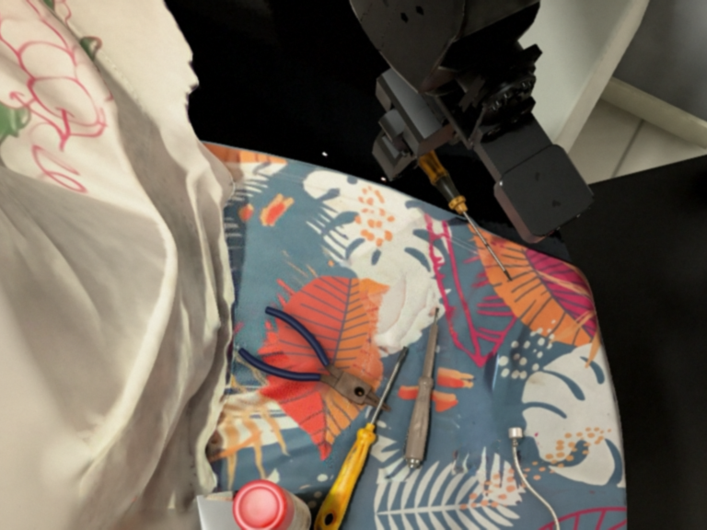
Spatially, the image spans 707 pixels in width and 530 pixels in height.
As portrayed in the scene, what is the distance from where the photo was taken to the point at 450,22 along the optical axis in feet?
1.533

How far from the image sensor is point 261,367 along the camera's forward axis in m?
0.829

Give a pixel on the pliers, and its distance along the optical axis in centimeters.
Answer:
[351,389], 81.8 centimeters

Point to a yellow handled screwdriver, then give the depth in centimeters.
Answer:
(343, 492), 79.0 centimeters

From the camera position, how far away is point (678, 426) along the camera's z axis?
1274 mm

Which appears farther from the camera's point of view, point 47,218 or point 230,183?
point 230,183

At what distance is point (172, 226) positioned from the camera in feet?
2.706

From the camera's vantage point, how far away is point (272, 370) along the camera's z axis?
82.7cm

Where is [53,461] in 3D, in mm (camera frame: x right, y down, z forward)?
(-190, 124, 649)

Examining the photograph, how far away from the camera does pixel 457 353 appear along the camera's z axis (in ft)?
2.722

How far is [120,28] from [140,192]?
213 millimetres

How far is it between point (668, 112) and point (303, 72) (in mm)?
921

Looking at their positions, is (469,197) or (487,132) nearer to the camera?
(487,132)

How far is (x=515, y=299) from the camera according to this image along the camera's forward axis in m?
0.840

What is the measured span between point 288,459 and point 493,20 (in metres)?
0.441

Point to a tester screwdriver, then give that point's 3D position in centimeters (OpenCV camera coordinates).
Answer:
(422, 414), at (5.4, 11.8, 80.3)

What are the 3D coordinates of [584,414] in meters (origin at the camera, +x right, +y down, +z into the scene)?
(0.184, 0.119, 0.806)

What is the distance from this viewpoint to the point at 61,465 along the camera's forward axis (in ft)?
2.134

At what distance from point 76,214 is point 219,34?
25.9cm

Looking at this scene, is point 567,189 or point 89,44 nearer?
point 567,189
